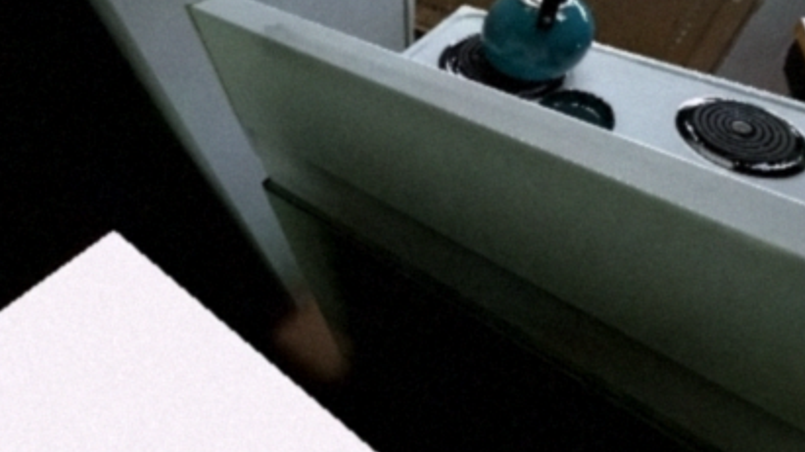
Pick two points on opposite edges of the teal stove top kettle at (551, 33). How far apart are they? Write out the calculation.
Real size ≈ 18.8 cm
Edge pixels: (481, 33), (593, 33)
Apparent size = 593 − 481 = 112 px
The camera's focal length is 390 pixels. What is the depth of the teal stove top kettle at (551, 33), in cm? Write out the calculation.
Distance = focal length × real size ÷ apparent size = 390 × 18.8 ÷ 112 = 65.5 cm
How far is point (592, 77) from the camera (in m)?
0.738
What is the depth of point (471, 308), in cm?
49.3
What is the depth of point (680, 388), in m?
0.365
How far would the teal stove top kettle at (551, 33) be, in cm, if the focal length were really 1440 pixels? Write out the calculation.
Distance = focal length × real size ÷ apparent size = 1440 × 18.8 ÷ 112 = 241.7 cm
